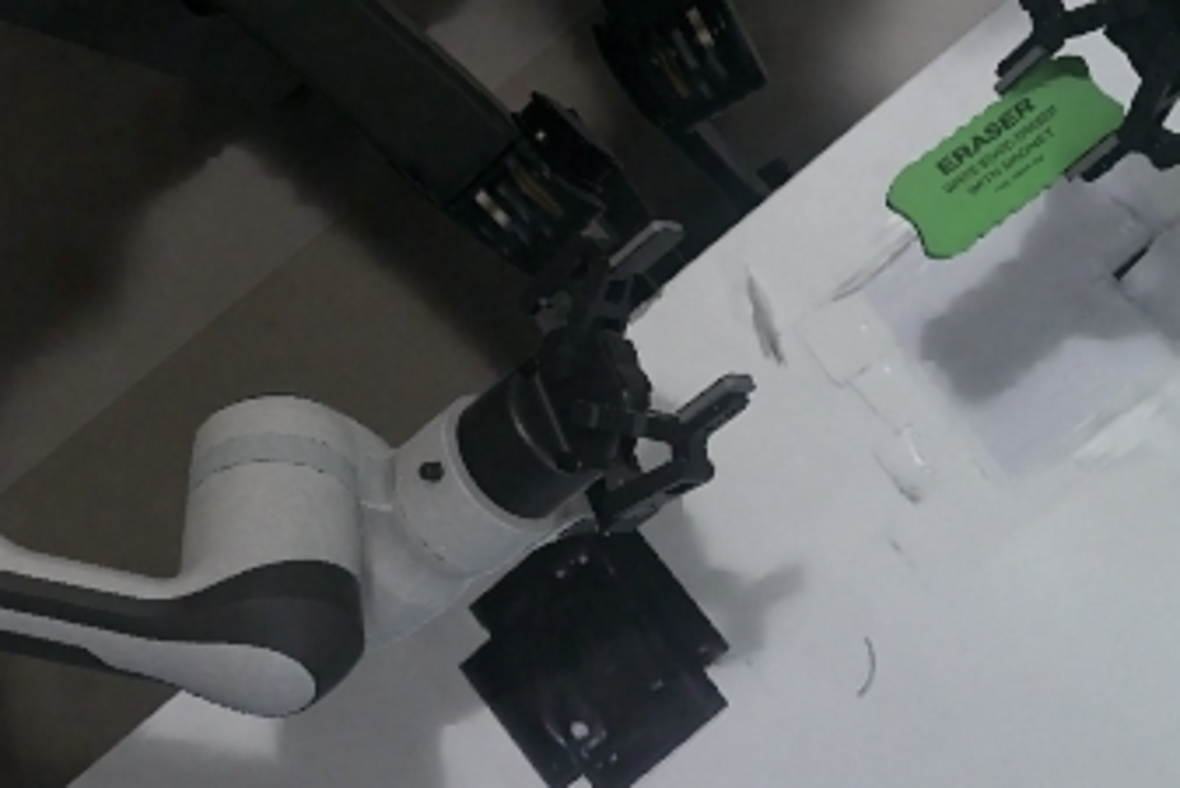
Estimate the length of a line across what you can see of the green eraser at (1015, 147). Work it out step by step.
Actual size ≈ 11.8 cm
Endpoints: (914, 226), (1097, 84)
Apparent size = √((1097 − 914)² + (226 − 84)²) = 232 px
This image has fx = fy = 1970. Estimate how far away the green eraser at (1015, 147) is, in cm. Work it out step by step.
Depth = focal length × actual size / apparent size = 1970 × 11.8 / 232 = 100.2 cm
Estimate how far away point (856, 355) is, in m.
1.248
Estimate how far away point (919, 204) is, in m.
1.021
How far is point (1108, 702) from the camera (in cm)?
120.0
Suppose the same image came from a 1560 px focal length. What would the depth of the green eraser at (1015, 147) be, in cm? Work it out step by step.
Depth = focal length × actual size / apparent size = 1560 × 11.8 / 232 = 79.3 cm
